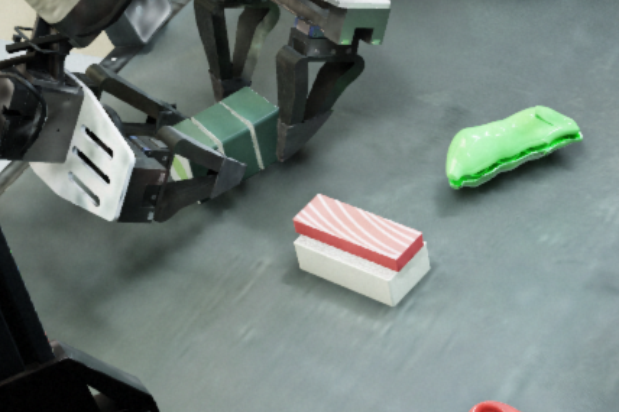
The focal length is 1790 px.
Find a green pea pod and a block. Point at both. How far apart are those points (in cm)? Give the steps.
Green pea pod: at (540, 127), depth ≈ 108.0 cm
Block: at (340, 269), depth ≈ 103.9 cm
Offset in the image plane ≈ 14.8 cm
Depth offset = 108.0 - 103.9 = 4.1 cm
Total distance = sqrt(offset in the image plane^2 + depth offset^2) = sqrt(14.8^2 + 4.1^2) = 15.4 cm
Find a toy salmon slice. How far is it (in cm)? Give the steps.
Pixel: (339, 219)
Edge pixels: (350, 254), (367, 211)
Span in the image = sqrt((367 - 350)^2 + (254 - 211)^2) = 46 px
True span ≈ 2.8 cm
Distance from the camera = focal length * true span / span in the image = 1790 * 2.8 / 46 = 109.0 cm
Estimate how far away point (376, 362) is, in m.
1.006
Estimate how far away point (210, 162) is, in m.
1.063
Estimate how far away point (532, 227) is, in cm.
106.5
